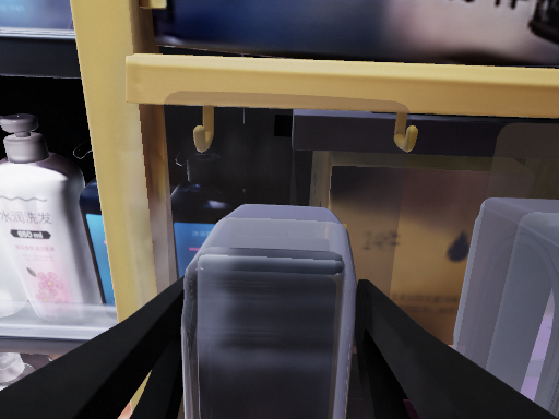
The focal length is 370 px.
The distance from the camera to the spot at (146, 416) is 91 mm.
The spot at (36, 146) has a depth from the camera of 344 mm.
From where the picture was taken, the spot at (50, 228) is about 360 mm away.
